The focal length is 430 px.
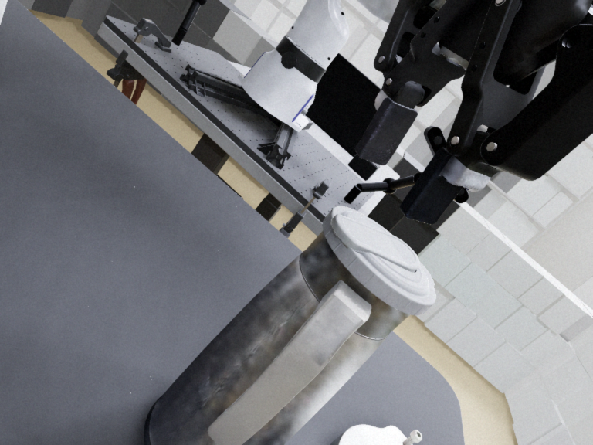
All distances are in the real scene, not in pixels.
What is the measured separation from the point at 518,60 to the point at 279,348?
0.20 metres

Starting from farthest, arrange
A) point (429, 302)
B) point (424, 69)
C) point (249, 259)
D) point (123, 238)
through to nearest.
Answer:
point (249, 259) → point (123, 238) → point (429, 302) → point (424, 69)

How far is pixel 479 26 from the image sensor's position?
0.19 meters

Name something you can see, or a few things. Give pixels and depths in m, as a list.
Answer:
- grey pitcher lid (387,279): 0.240 m

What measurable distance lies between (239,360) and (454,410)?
0.54 m

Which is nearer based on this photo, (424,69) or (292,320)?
(424,69)

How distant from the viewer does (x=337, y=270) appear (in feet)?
0.82

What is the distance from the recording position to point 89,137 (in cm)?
60.4

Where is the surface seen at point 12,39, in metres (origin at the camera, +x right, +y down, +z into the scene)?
(-0.451, -0.292, 0.679)

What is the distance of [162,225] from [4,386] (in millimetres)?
283

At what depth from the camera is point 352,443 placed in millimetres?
446

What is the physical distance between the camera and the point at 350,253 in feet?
0.79

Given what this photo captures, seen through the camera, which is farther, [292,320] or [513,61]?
[292,320]

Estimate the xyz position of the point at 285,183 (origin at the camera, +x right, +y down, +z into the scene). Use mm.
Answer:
(-21, -75, 816)

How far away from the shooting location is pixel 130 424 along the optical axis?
0.34 m

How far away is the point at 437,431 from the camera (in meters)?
0.61

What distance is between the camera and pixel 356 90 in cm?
143.1

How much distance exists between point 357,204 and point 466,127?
2.780ft
